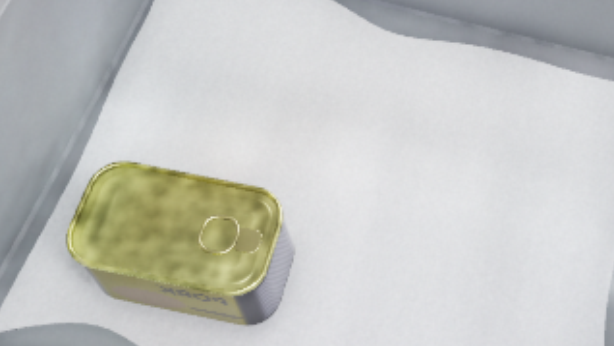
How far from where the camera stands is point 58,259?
0.525 m

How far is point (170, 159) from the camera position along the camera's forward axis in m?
0.544

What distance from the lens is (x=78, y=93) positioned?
550 mm

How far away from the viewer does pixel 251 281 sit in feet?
1.494

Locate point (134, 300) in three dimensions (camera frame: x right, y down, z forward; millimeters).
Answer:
(-85, 63, 503)

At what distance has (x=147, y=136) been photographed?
21.72 inches

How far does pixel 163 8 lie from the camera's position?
1.932ft

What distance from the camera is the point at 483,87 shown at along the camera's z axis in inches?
21.34

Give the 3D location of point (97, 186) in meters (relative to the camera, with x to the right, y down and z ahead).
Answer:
(-0.100, 0.006, 0.485)

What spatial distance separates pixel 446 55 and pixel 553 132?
7.9cm

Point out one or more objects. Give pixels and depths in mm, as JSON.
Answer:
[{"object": "gold rectangular can", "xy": [141, 221], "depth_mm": 475}]

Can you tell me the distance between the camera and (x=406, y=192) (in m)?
0.519
